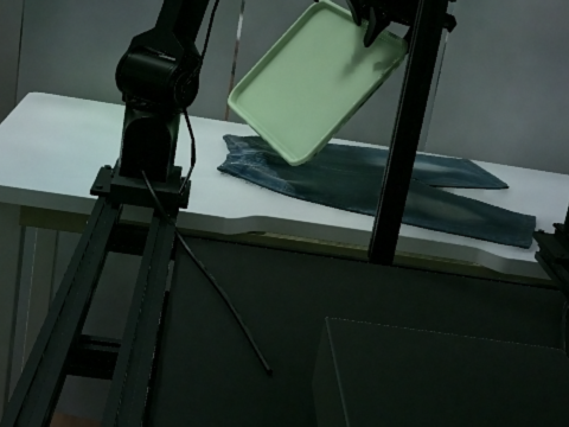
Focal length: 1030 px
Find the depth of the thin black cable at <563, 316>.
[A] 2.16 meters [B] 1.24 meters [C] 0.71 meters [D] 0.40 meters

[B]

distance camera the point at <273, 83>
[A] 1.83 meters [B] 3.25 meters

[A]

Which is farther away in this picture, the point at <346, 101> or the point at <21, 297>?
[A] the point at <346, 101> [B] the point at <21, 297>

[B]

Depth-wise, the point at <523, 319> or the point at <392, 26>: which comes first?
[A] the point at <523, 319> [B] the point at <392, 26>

[A]

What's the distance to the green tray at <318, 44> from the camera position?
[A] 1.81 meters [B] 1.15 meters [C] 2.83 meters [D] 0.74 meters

[A]

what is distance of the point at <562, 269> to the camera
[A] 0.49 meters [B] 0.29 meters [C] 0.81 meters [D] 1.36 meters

[D]

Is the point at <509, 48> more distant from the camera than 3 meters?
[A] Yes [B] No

[B]

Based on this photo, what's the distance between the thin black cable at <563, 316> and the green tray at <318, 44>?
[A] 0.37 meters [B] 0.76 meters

[B]

